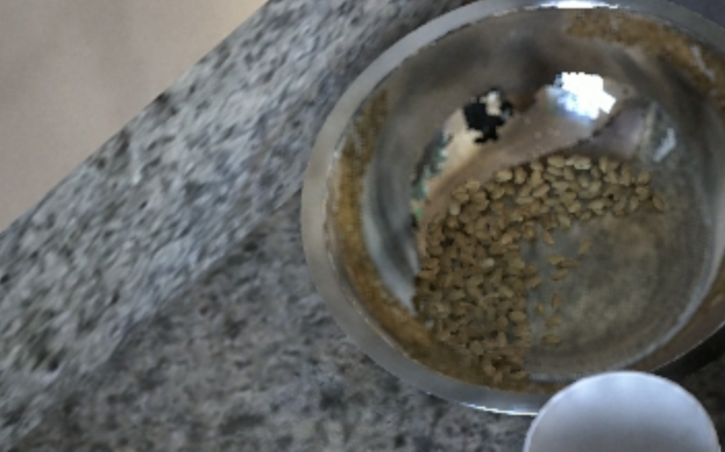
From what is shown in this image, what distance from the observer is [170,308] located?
5.295 feet

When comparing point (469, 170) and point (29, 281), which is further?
point (469, 170)

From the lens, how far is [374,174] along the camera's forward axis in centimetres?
158.9

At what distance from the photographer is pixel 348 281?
5.045ft

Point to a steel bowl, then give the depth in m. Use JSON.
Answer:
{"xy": [387, 155], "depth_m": 1.595}

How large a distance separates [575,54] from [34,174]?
71.0 cm

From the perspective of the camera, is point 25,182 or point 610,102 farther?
point 610,102

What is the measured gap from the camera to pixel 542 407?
4.685 ft

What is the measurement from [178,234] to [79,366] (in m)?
0.082

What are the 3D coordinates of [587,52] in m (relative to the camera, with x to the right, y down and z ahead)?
(0.113, -0.087, 1.605)

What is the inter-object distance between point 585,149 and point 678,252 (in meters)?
0.077

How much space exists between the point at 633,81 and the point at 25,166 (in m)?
0.721

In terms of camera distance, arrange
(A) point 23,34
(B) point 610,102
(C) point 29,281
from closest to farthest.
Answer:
(A) point 23,34
(C) point 29,281
(B) point 610,102

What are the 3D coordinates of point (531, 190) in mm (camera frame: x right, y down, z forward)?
(86, -18, 1618)

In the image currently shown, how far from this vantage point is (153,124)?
4.968 ft

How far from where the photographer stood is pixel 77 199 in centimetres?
150.3

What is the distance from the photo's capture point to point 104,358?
1598 mm

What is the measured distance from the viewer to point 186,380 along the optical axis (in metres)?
1.589
